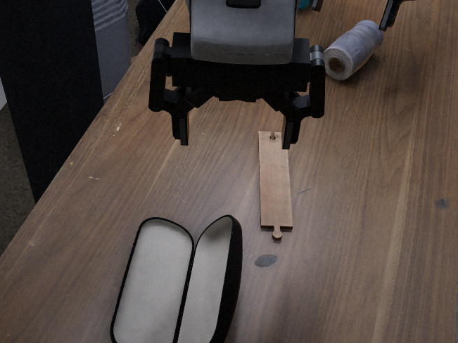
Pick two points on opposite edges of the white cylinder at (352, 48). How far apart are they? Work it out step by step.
Actual span ≈ 10.4 cm
Edges: (327, 74), (377, 24)
Span in the image = √((377 - 327)² + (74 - 24)²) = 71 px
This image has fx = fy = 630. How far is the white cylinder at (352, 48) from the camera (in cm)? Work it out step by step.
Depth = focal length × actual span / span in the image = 630 × 10.4 / 71 = 92.3 cm
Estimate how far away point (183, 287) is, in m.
0.640
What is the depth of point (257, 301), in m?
0.647
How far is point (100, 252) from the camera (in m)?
0.667
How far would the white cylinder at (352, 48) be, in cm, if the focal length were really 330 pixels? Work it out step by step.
Depth = focal length × actual span / span in the image = 330 × 10.4 / 71 = 48.3 cm
